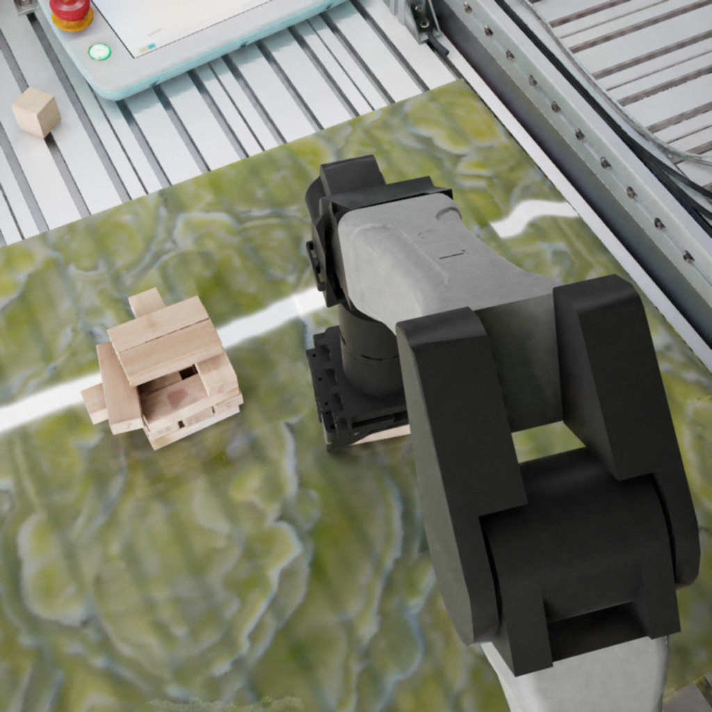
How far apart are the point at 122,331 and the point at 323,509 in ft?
0.673

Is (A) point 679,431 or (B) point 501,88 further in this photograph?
(B) point 501,88

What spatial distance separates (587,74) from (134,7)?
0.463 meters

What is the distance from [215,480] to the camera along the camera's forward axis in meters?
0.809

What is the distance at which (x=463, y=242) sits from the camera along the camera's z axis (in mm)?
482

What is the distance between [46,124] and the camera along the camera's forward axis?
3.328 feet

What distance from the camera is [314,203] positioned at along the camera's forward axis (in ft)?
2.276

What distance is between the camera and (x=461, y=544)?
1.221ft

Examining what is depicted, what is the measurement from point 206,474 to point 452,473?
1.531 ft

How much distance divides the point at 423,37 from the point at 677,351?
0.444m

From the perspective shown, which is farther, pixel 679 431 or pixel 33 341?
pixel 33 341

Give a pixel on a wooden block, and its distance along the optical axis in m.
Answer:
[212, 374], 0.792 m

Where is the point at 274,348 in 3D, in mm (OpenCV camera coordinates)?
(-68, -6, 878)

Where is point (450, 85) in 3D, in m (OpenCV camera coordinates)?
(0.096, -0.273, 1.055)

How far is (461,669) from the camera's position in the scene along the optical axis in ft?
2.382

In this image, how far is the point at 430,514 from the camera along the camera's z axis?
40.9 centimetres

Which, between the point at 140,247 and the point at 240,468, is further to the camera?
the point at 140,247

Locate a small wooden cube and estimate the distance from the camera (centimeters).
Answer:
[42, 117], 100.5 centimeters

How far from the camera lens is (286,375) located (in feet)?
2.829
